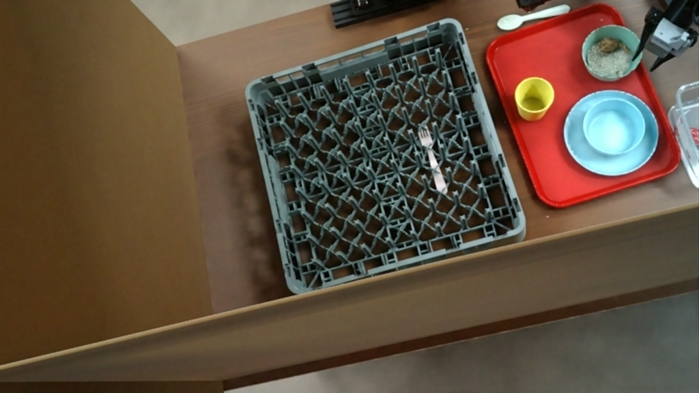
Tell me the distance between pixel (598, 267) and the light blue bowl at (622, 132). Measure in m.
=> 0.67
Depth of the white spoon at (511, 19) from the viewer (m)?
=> 1.60
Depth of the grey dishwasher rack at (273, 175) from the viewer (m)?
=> 1.56
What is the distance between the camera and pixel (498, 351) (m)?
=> 2.17
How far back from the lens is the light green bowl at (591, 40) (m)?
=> 1.53
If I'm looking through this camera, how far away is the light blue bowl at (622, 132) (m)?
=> 1.49
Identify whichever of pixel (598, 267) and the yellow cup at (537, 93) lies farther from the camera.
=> yellow cup at (537, 93)
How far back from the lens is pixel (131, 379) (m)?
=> 1.12
